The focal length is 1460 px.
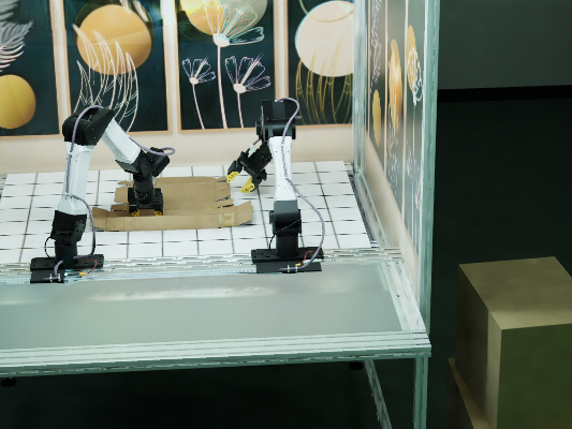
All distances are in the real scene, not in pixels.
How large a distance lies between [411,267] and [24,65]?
148.8cm

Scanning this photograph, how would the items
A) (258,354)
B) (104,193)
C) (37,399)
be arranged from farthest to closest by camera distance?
(37,399) → (104,193) → (258,354)

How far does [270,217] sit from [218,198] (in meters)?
0.48

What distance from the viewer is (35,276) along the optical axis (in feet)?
13.05

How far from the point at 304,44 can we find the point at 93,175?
79.5 cm

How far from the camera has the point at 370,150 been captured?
4679mm

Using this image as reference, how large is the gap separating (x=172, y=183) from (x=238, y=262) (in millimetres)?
637

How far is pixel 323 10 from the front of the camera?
182.72 inches

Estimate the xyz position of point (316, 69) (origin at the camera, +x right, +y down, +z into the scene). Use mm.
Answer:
(97, -469, 4715)

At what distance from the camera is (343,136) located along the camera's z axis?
4.81 meters

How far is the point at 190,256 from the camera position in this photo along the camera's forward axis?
161.68 inches

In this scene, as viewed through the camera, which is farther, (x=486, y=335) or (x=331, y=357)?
(x=486, y=335)

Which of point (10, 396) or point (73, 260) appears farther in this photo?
point (10, 396)

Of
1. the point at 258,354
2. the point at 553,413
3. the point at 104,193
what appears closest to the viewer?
the point at 258,354

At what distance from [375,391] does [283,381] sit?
54.4 cm

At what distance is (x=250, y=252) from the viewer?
4133 millimetres

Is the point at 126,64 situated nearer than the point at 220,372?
Yes

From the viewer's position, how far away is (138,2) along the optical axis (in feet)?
15.04

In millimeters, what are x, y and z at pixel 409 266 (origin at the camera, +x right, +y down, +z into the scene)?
(336, 142, 3986)

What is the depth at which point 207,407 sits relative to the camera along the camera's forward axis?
191.90 inches

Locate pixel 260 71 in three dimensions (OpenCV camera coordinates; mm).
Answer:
(-83, -461, 4703)

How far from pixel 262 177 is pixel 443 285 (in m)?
1.48

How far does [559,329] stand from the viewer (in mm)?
3735
